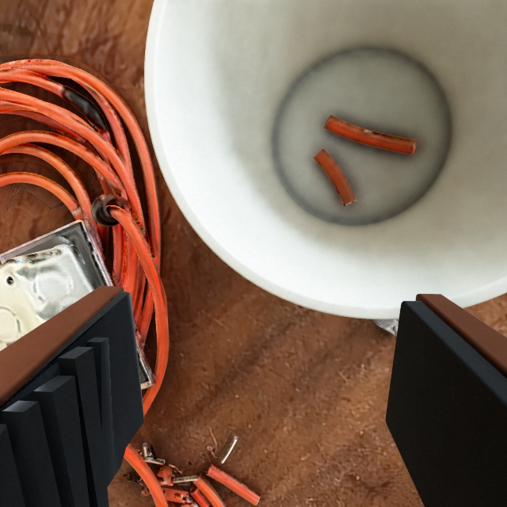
would 240mm of forward travel leave the gripper short of the orange sheath located at (212, 473)
Reply YES or NO.

NO

How far across, left or right, is the orange sheath located at (212, 473) from the jaws? (Unit: mm) Count left as positive.

38

find the forward offset of the surface at (310, 500) from the fingertips along the gripper's pointing direction
(Unit: mm)

140

How far does the surface at (310, 500) sit to either side of the jaws? (Unit: mm) Count left as positive.

-34

Which way is the surface at (323, 377) from the fingertips, left or right, and how far? (Unit: mm) Count left as positive.

-40

How far must the end effector travel sideways and vertically to aim directly at the surface at (190, 459)? (Unit: mm) Count left and up as positive.

57, -192

How far is the surface at (190, 459) in front of your fingers, counting only the gripper's forward direction? (Unit: mm)

161

Robot self-check: advance 320mm in gripper direction; still short of the surface at (323, 377)? Reply YES or NO.

NO

